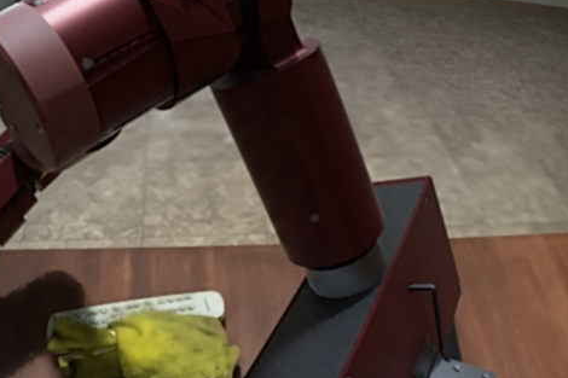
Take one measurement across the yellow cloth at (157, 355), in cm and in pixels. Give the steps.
Actual span ≈ 17.3 cm
Edges: (49, 345), (235, 363)
Span in the image = √((235 − 49)² + (363 − 345)²) = 187 px
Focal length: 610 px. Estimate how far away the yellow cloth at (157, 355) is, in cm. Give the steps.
Distance = focal length × actual span / span in the image = 610 × 17.3 / 187 = 56.4 cm
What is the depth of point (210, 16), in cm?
18.4
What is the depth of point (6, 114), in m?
0.202
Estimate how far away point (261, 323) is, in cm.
60.0
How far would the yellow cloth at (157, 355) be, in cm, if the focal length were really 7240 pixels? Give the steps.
Distance = focal length × actual span / span in the image = 7240 × 17.3 / 187 = 669.8 cm
